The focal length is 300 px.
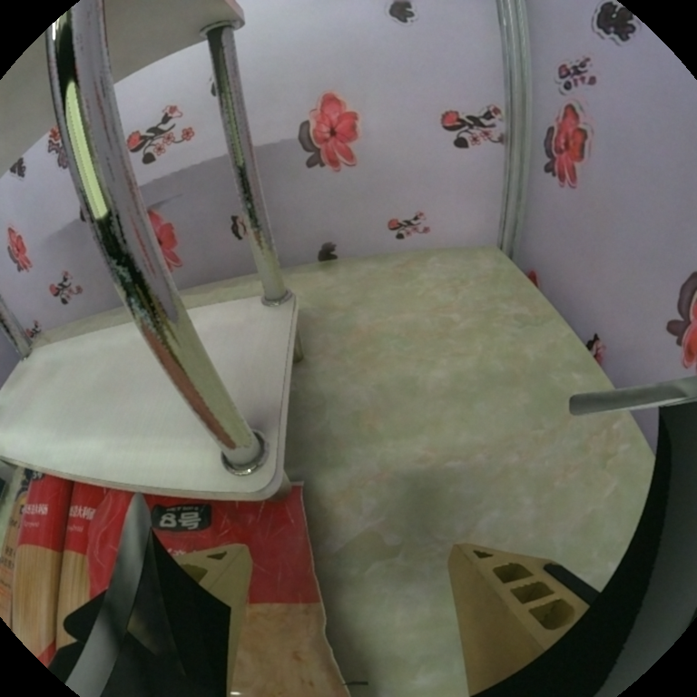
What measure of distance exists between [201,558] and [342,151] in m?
0.456

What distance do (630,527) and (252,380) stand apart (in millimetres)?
324

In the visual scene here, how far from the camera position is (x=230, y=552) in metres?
0.079

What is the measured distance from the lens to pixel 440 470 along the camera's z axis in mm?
217

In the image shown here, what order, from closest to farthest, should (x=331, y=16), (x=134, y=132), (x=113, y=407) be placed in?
1. (x=113, y=407)
2. (x=331, y=16)
3. (x=134, y=132)

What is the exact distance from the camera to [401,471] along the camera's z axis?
0.222 metres

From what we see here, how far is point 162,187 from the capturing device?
14.45 inches

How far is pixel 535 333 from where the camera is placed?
0.310 m

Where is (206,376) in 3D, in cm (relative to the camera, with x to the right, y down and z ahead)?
(-5.7, 1.1, 11.2)

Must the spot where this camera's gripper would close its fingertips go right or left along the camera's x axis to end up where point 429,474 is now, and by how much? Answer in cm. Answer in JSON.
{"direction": "right", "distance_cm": 6.3}

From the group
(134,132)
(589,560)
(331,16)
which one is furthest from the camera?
(134,132)

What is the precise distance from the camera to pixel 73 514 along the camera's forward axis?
0.487 feet

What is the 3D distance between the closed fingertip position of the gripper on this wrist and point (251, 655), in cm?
9.8

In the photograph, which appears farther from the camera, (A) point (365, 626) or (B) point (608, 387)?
(B) point (608, 387)

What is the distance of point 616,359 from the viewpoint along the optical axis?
10.34 inches

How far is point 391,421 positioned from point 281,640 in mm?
192

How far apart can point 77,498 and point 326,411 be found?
9.67 inches

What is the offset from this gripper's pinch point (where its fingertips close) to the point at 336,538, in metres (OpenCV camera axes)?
(-0.009, 0.061, 0.099)

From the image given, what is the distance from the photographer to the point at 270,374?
204 mm

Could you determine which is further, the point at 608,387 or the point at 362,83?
the point at 362,83

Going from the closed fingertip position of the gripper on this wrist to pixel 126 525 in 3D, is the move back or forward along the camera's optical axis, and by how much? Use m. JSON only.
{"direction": "back", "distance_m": 0.079}

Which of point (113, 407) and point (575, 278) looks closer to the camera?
point (113, 407)

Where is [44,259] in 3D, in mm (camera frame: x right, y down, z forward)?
(-650, -191, 391)

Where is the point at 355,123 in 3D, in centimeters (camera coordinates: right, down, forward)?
(0.9, -31.1, 34.0)

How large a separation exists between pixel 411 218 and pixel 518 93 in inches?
10.58

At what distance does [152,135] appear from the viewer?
30.7cm

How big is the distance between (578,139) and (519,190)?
151 mm
